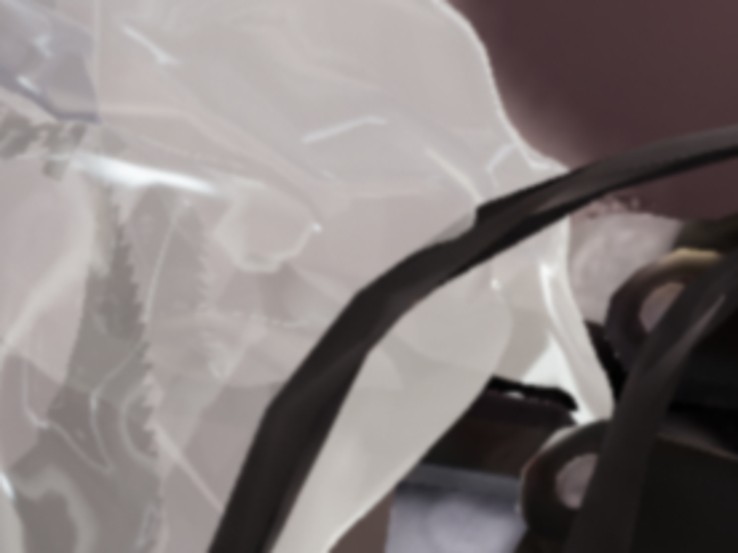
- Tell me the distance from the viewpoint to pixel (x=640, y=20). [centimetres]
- Approximately 57.2cm.
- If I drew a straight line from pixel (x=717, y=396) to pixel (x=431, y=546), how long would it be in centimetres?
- Approximately 2.6cm.
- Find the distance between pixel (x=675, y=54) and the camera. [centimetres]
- Approximately 57.1cm.
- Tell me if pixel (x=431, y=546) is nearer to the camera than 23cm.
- No.
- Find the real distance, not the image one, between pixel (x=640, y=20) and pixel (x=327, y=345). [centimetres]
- Approximately 13.5cm.
